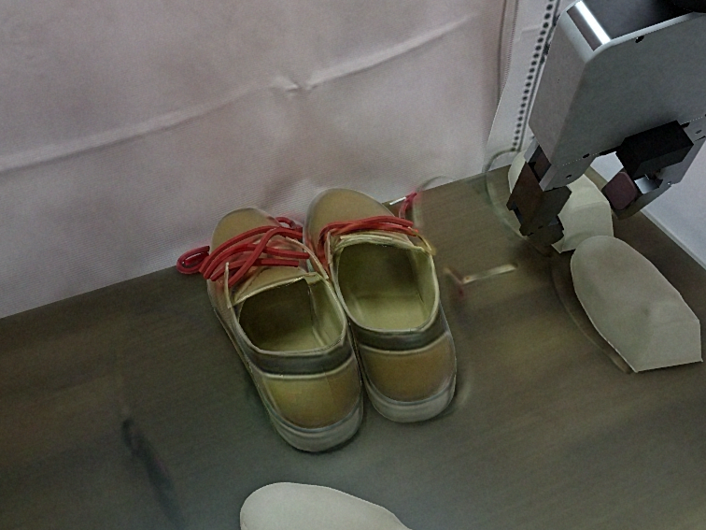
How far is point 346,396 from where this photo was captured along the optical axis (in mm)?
486

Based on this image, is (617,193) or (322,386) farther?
(617,193)

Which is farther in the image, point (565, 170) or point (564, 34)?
point (565, 170)

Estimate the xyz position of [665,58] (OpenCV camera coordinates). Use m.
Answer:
(0.190, -0.126, 0.411)

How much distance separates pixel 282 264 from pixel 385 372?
119 mm

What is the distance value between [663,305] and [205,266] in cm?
37.8

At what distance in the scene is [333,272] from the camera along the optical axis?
0.536 metres

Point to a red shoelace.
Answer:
(290, 232)

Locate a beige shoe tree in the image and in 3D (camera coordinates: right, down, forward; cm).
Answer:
(642,293), at (23.9, 2.3, 55.7)

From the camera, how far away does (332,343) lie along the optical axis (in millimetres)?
481

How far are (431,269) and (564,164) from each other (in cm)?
13.2

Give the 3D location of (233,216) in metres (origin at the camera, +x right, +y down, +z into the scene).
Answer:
(-0.117, -0.048, 0.633)

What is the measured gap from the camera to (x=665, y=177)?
0.585 meters

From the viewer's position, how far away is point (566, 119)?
43.7cm

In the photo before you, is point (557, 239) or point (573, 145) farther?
point (557, 239)

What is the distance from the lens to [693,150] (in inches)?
21.86

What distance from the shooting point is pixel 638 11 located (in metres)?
0.387

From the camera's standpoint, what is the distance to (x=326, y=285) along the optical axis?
524mm

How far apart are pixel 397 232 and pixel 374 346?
108mm
